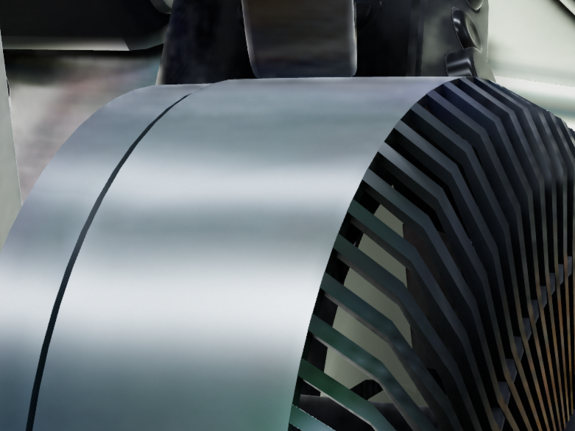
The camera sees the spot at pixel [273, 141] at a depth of 516 millimetres.
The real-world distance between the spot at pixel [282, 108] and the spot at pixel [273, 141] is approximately 15 millimetres.
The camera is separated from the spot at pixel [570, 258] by 531 millimetres.
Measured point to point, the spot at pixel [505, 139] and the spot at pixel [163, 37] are 524 millimetres apart.
